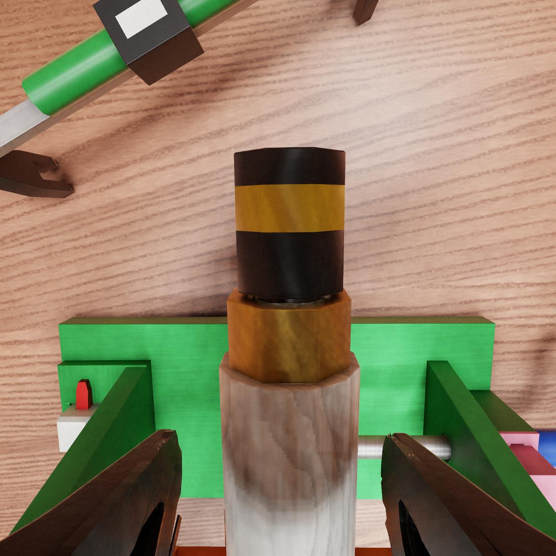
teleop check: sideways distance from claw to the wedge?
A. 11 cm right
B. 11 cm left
B.
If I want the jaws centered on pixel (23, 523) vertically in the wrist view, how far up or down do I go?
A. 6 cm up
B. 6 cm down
B.
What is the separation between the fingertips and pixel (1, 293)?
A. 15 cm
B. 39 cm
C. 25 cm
C.
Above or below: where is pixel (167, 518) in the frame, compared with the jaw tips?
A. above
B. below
B.
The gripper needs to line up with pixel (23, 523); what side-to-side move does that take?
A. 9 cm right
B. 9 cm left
B.
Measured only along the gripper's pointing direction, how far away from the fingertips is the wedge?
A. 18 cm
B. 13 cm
B.
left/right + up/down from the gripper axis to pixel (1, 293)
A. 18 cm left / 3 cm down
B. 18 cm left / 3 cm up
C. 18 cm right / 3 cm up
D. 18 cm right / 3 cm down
A.
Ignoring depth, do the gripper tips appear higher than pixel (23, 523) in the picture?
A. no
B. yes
B.
